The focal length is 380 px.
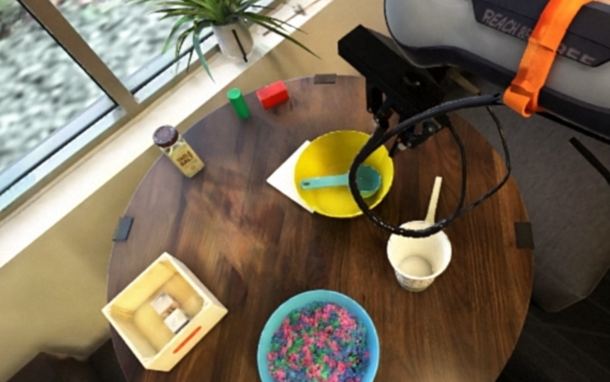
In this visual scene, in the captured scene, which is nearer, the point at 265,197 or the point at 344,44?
the point at 344,44

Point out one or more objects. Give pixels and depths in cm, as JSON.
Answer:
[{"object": "wooden box", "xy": [142, 322], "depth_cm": 65.7}, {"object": "blue bowl", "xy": [284, 310], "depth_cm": 56.1}, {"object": "seasoning jar", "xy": [178, 156], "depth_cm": 74.8}]

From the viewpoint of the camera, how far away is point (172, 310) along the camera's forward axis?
25.25 inches

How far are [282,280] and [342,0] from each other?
1.069m

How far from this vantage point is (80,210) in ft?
3.717

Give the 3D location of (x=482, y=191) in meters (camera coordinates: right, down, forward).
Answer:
(0.326, 0.004, 0.649)

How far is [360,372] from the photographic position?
511 mm

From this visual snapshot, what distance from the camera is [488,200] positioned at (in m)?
0.638

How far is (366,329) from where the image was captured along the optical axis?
0.534 m

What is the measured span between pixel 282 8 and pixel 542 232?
3.866 feet

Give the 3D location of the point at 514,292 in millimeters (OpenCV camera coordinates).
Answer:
(336, 163, 549)

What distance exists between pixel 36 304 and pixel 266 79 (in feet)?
3.257

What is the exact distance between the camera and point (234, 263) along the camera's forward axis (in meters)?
0.683

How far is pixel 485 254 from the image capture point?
59.0 cm

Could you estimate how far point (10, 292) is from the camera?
1.129 metres

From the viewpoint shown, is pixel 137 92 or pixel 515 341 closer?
pixel 515 341

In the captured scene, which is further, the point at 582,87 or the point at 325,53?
the point at 325,53

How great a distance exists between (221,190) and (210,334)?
0.279m
